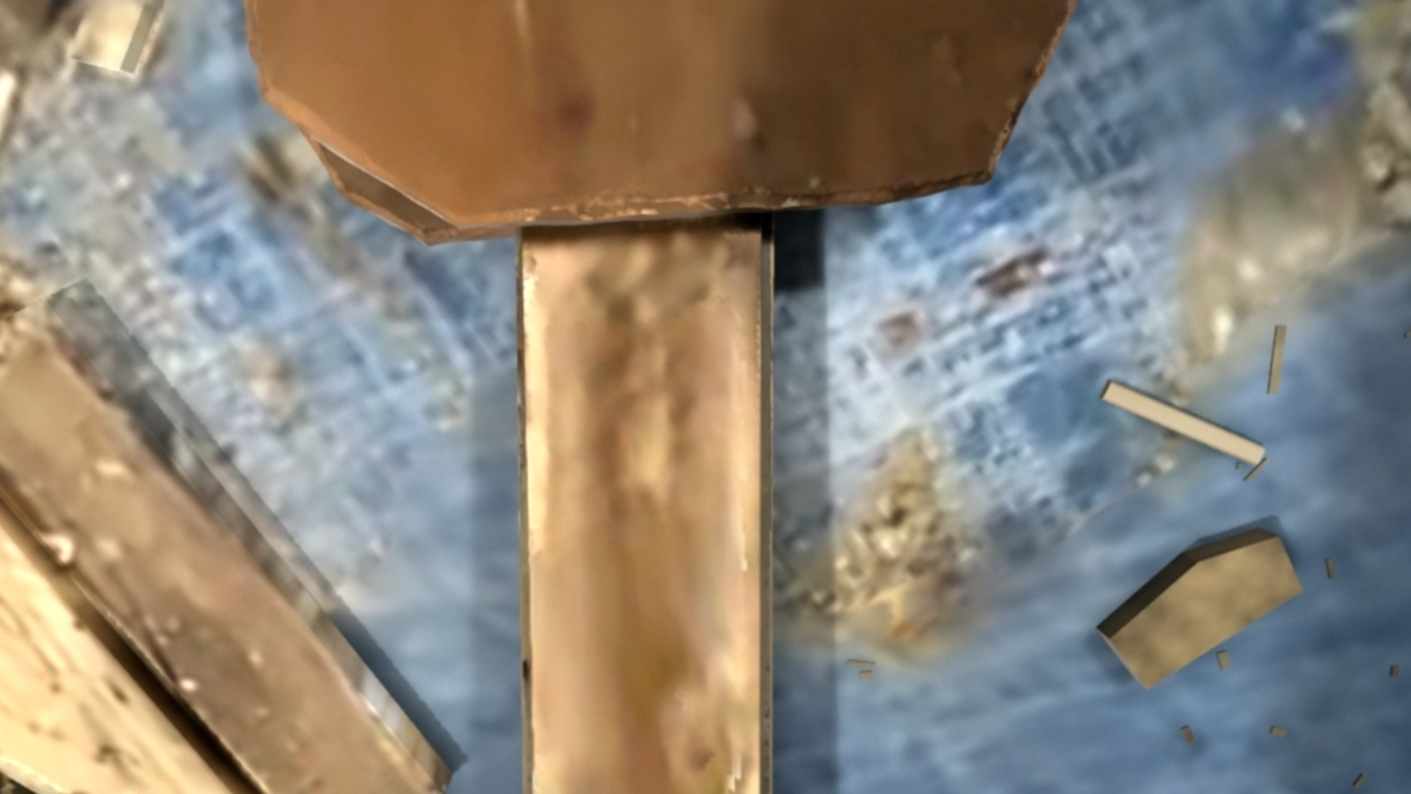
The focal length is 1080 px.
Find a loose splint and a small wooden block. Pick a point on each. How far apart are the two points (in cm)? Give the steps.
Loose splint: at (1237, 449), depth ≈ 31.9 cm
Small wooden block: at (1171, 604), depth ≈ 32.0 cm
Difference across the image ≈ 5.0 cm
Depth difference = 32.0 − 31.9 = 0.1 cm
Straight-line distance = √(difference across the image² + depth difference²) = √(5.0² + 0.1²) = 5.0 cm
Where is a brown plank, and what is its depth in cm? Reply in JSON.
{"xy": [224, 575], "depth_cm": 31.3}
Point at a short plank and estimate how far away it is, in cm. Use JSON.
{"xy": [31, 699], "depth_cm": 31.3}
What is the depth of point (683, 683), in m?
0.26
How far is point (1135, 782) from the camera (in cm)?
34.3
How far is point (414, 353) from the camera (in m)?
0.32
